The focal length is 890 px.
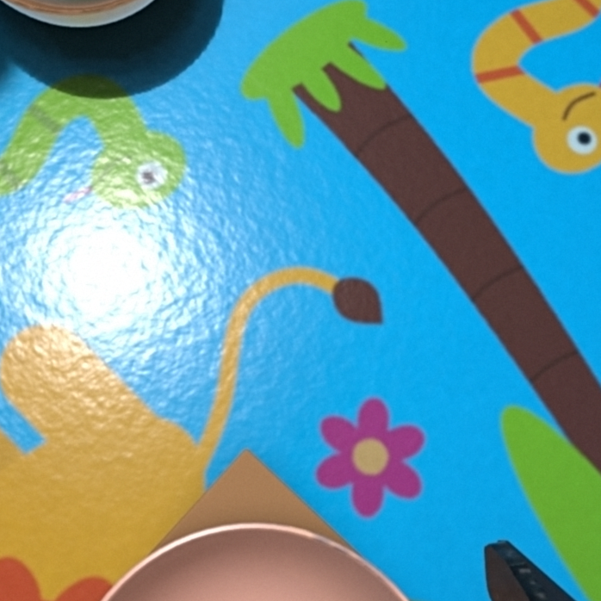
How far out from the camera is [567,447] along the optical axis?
10.75 inches

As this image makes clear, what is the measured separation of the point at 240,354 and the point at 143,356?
30 mm

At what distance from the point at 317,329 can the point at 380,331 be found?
0.063 ft

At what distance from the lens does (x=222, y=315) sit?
272mm

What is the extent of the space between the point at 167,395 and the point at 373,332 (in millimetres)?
66

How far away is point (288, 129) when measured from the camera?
0.288 m

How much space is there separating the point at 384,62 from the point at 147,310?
114 millimetres

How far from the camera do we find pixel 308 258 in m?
0.279

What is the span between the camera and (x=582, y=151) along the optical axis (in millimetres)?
295

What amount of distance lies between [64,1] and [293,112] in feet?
0.266

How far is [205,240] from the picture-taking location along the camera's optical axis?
0.277m

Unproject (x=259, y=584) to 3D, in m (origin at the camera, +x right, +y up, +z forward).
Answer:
(-0.010, -0.065, 0.204)

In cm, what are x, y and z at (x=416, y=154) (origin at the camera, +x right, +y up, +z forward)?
(3.7, 4.7, 29.0)

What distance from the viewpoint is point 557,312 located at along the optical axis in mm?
282

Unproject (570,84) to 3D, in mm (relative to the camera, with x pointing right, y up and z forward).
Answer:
(89, 72, 300)

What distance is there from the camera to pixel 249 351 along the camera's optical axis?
0.271 m

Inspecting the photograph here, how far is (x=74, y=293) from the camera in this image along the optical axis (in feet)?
0.885

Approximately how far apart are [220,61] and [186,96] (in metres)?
0.017
